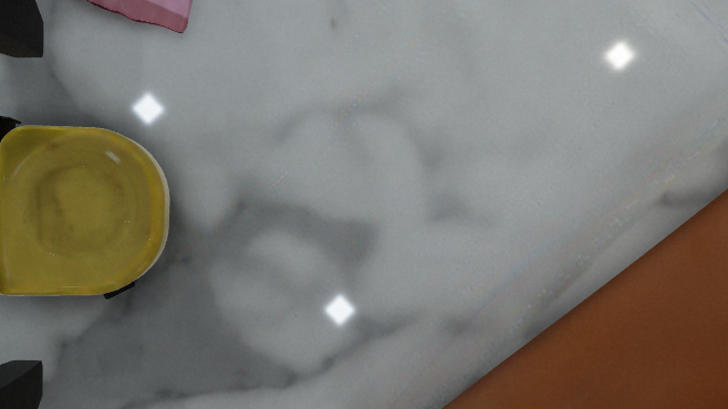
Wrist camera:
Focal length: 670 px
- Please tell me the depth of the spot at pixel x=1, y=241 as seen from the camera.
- roughly 195 millimeters
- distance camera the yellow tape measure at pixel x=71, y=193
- roughly 199 millimeters
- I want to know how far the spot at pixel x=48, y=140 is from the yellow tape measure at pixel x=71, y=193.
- roughly 17 millimeters
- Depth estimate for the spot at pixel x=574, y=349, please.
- roughly 216 millimeters
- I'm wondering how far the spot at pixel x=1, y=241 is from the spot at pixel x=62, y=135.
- roughly 36 millimeters
